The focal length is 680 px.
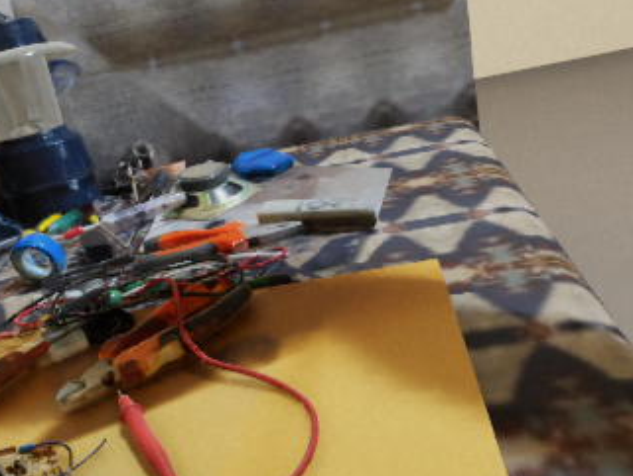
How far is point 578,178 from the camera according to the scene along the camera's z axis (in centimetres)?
174.7

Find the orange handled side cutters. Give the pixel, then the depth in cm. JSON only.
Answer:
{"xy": [117, 354], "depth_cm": 42.8}

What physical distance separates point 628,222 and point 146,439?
1364 millimetres

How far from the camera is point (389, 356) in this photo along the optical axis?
39.0 centimetres

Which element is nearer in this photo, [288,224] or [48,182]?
[288,224]

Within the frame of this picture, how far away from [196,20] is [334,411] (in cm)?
64.5

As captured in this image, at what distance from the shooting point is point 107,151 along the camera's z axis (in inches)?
35.84

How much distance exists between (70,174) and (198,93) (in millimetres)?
196

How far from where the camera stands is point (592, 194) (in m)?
1.644

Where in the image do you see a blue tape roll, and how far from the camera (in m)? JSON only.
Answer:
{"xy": [20, 263], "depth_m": 0.631}

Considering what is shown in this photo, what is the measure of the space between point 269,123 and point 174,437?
0.599 m

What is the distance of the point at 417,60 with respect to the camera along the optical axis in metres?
0.875

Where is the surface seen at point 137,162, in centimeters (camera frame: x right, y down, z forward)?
(-23.7, -9.6, 91.1)

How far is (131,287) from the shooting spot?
553mm

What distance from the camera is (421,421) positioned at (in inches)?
13.06

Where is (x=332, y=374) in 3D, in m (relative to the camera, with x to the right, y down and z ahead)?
(0.009, 0.078, 0.384)

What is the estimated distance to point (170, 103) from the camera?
89.5 cm
